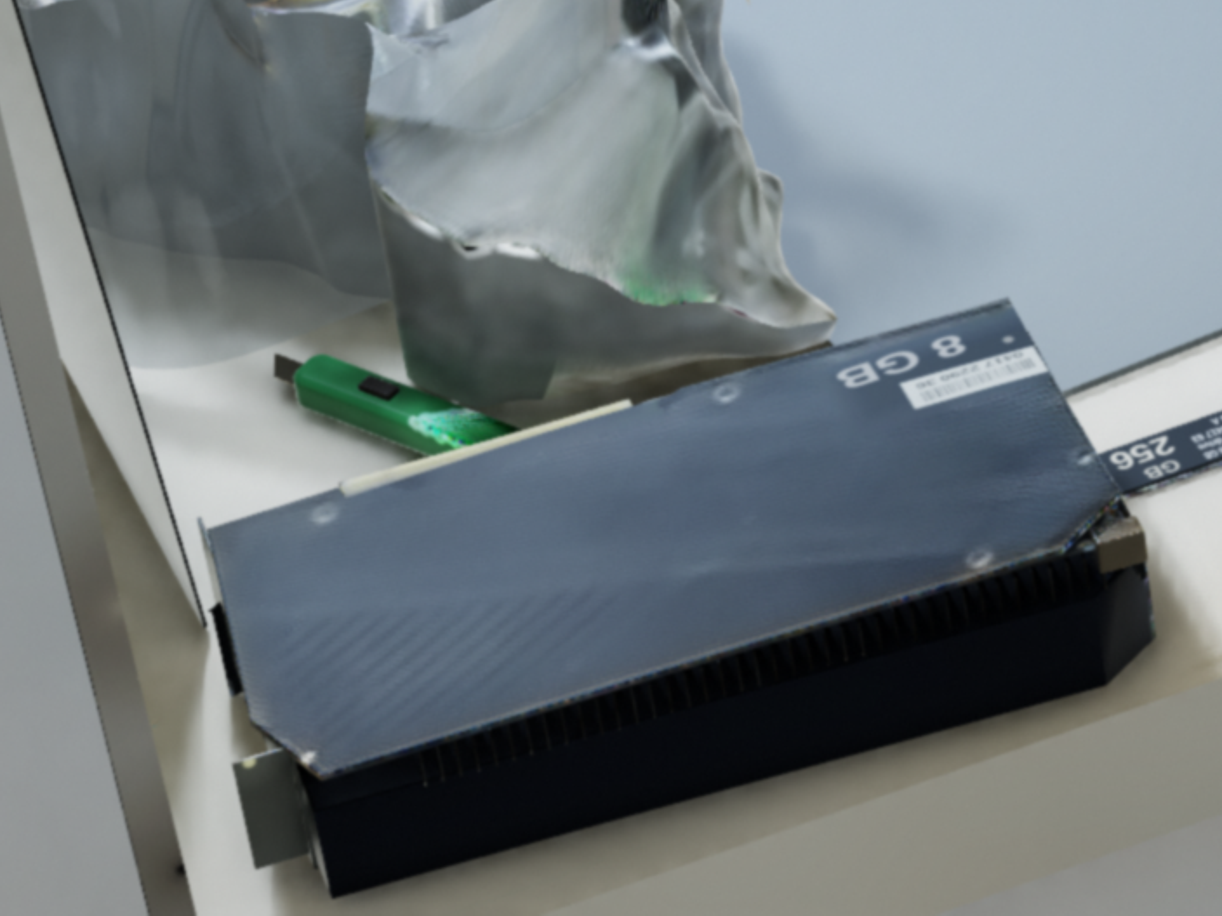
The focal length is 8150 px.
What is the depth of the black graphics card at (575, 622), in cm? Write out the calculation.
True size ≈ 24.5 cm
Edges: (248, 712), (1110, 476)
Apparent size = √((1110 - 248)² + (712 - 476)²) = 894 px
Distance = focal length × true size / apparent size = 8150 × 24.5 / 894 = 223.4 cm
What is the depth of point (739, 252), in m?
2.376
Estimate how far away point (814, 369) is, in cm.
229.4
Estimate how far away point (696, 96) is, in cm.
236.8
